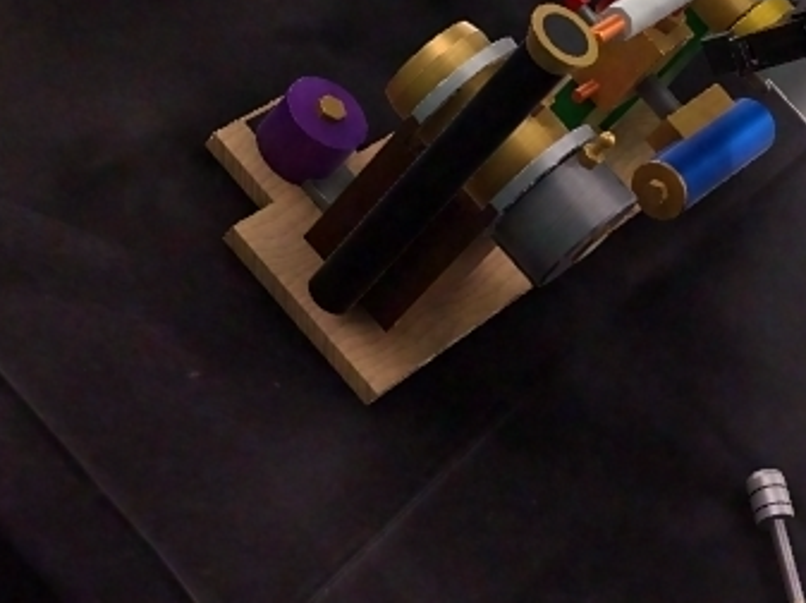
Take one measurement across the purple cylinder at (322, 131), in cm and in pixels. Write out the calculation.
Real span ≈ 4.8 cm
Endpoints: (284, 179), (351, 95)
Span in the image = √((351 - 284)² + (179 - 95)²) = 107 px
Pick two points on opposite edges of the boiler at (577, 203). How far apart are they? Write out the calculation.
Real span ≈ 5.8 cm
Endpoints: (511, 260), (614, 172)
Span in the image = √((614 - 511)² + (260 - 172)²) = 135 px
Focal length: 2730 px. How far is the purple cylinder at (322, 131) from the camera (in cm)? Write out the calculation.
Depth = focal length × real span / span in the image = 2730 × 4.8 / 107 = 122.5 cm
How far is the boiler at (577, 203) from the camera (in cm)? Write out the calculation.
Depth = focal length × real span / span in the image = 2730 × 5.8 / 135 = 117.3 cm
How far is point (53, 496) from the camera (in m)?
1.049
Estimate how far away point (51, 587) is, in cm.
102.5
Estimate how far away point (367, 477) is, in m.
1.150
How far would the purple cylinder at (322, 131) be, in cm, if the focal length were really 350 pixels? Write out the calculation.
Depth = focal length × real span / span in the image = 350 × 4.8 / 107 = 15.7 cm
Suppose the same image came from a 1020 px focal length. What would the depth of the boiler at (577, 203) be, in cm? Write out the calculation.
Depth = focal length × real span / span in the image = 1020 × 5.8 / 135 = 43.8 cm
